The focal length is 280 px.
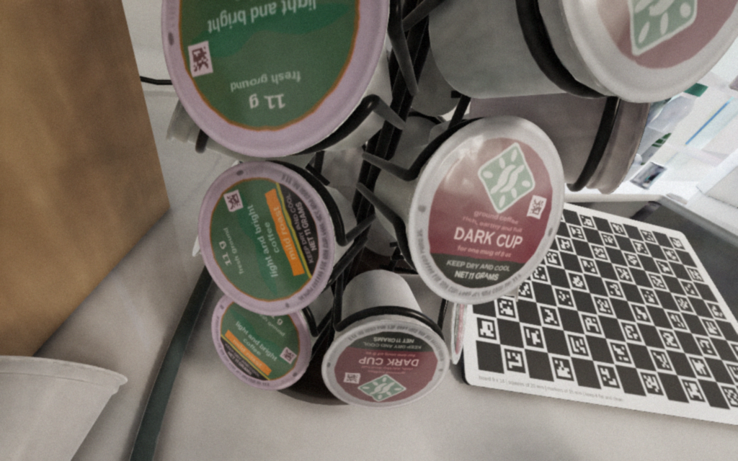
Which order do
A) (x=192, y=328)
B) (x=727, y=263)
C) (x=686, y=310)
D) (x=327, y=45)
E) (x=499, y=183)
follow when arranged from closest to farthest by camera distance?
1. (x=327, y=45)
2. (x=499, y=183)
3. (x=192, y=328)
4. (x=686, y=310)
5. (x=727, y=263)

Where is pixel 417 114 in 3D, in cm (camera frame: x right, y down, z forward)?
(3.2, -7.6, 18.3)

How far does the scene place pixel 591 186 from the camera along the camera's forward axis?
0.307 feet

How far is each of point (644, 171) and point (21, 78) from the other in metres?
1.025

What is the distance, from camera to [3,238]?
121 mm

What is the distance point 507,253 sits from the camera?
78 mm

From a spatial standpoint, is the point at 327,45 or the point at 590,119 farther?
the point at 590,119

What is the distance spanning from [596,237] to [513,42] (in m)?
0.327

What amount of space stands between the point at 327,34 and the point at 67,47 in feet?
0.556

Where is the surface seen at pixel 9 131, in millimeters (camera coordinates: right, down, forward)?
(-150, -41, 116)

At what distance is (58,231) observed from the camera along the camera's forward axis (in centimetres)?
14.7

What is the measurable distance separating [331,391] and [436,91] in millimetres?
156

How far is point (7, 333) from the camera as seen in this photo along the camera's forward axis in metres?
0.130

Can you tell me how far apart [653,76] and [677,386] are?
12.01 inches

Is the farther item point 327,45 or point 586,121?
point 586,121

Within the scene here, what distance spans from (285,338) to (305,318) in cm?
1.2

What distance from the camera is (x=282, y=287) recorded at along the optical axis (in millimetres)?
89

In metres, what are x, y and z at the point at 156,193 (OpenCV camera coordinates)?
(-0.172, -0.030, 0.225)

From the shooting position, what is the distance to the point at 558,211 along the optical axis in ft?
0.268

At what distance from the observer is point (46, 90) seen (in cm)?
12.8

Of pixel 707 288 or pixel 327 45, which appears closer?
pixel 327 45

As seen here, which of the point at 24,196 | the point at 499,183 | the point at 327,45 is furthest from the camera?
the point at 24,196

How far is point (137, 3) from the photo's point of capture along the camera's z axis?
0.537 metres
